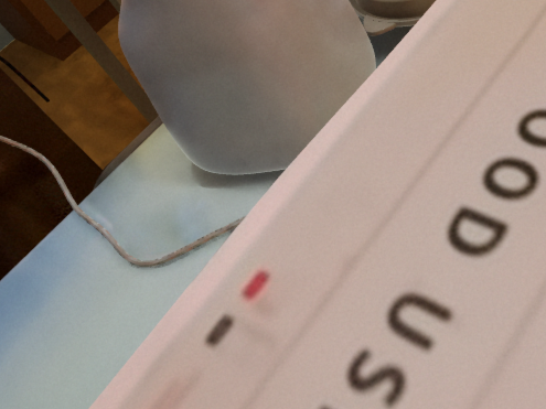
Input: What depth does the camera see the white cling wrap box at pixel (515, 189) at?
Output: I'd say 19.6 centimeters.
Input: Between the spot at (276, 12) and the power cord at pixel (62, 183), what's the distance?
Output: Roughly 27.6 centimeters in a straight line.
Input: I want to know how far the spot at (266, 164) is from the camera.
Output: Close to 46.1 centimeters.
Input: How far does the camera sit from the spot at (421, 398)?
Output: Looks like 17.0 centimeters.
Input: Order the power cord at pixel (62, 183) and the spot at (267, 130) by distance to the camera: which is closest?
Output: That's the spot at (267, 130).
Input: Of the spot at (276, 12) and the spot at (494, 67), which has the smaller depth?
Output: It looks like the spot at (494, 67) is nearer.
